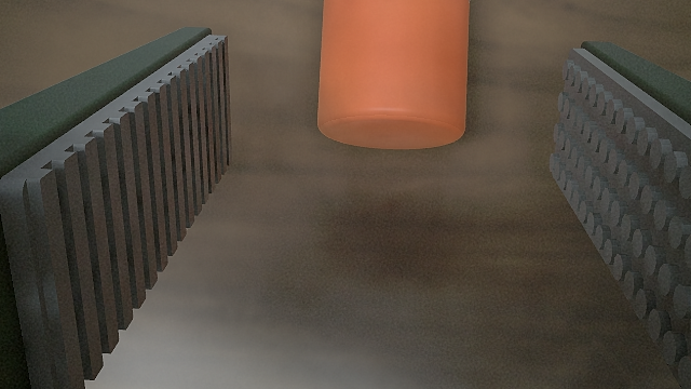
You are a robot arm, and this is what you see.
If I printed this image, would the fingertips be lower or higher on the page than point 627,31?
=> In the image, the fingertips appear lower than point 627,31.
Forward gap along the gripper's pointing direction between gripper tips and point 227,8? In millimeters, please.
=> The gripper's remaining advance to be level with point 227,8 is 35 millimeters.
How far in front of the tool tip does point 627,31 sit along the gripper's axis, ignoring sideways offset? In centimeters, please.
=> To be level with point 627,31, the gripper must still advance 3.4 centimeters.
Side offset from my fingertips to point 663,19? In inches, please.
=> Centering the tool tip on point 663,19 calls for a sideways translation of 2.2 inches to the right.
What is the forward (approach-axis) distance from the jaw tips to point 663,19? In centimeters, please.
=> Point 663,19 lies ahead of the gripper tips, along the gripper axis, by 3.5 centimeters.
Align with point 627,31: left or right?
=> Horizontally, point 627,31 is offset from the gripper to the right.
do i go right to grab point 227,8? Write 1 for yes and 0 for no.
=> 0
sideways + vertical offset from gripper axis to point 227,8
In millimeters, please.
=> To center point 227,8 on the tool axis, the gripper moves 35 millimeters to the left and 11 millimeters up.
